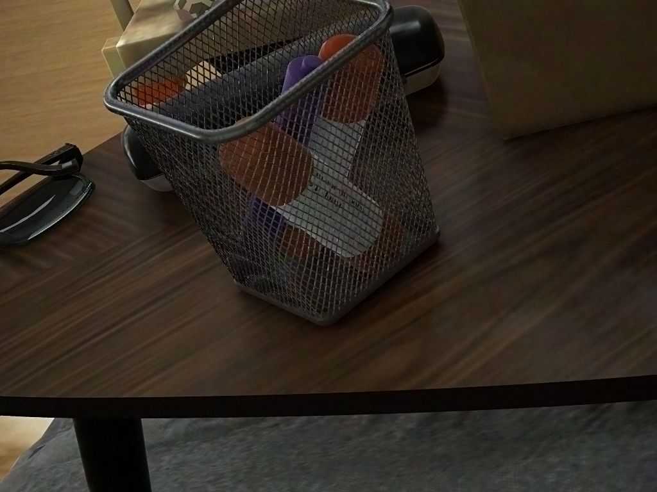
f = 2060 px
<question>Which has the larger distance to the camera, the container at (314, 300) or the sunglasses at (68, 180)?</question>
<answer>the sunglasses</answer>
<question>The spot at pixel (332, 236) is how far from the camera?</question>
<answer>81.9 cm</answer>
<question>How far away from the viewer does the spot at pixel (231, 314) sit?</question>
<answer>87.0 cm</answer>
<question>Compute the depth of the spot at pixel (274, 489) in camera coordinates.</question>
<answer>155.4 cm</answer>
